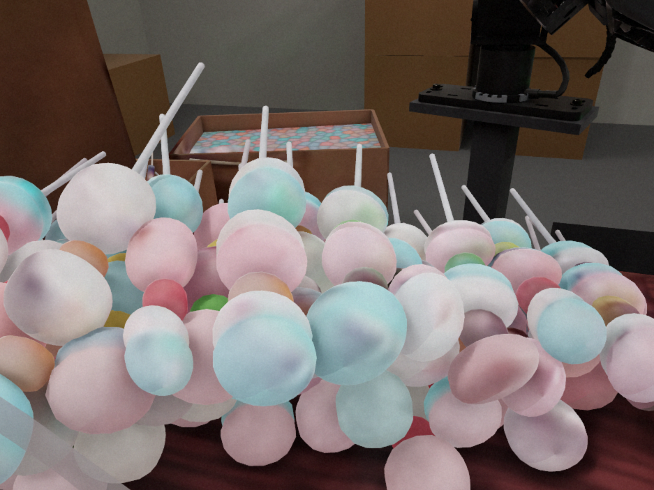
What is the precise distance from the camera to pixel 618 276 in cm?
21.5

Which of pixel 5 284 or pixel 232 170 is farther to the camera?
pixel 232 170

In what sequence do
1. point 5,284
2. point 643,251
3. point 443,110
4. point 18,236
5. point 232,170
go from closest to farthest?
1. point 5,284
2. point 18,236
3. point 443,110
4. point 643,251
5. point 232,170

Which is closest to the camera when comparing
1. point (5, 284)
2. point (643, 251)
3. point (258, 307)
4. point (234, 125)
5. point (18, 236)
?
point (258, 307)

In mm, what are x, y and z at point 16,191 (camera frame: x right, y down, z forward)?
(-121, -21, 190)

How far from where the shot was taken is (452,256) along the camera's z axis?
22.1cm

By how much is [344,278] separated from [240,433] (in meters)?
0.080

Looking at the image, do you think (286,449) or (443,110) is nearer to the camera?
(286,449)

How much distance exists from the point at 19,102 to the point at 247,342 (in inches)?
13.98

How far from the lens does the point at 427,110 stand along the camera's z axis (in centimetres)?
65.4

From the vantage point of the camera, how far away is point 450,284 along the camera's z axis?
159 millimetres

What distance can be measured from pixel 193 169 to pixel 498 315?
919 mm

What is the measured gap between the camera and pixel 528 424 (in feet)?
0.643

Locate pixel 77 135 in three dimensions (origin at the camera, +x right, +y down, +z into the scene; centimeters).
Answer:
(-21.4, -9.4, 42.0)

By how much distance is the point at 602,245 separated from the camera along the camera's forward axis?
2.773 ft

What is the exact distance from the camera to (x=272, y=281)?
141 millimetres

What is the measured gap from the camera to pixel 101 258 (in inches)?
5.98

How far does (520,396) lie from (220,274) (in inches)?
4.66

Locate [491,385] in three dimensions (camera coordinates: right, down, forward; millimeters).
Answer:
(53, 45, 162)

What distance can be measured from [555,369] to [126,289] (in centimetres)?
15.4

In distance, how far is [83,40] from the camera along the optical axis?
422 millimetres

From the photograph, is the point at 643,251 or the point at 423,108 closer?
the point at 423,108

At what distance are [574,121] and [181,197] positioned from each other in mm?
514
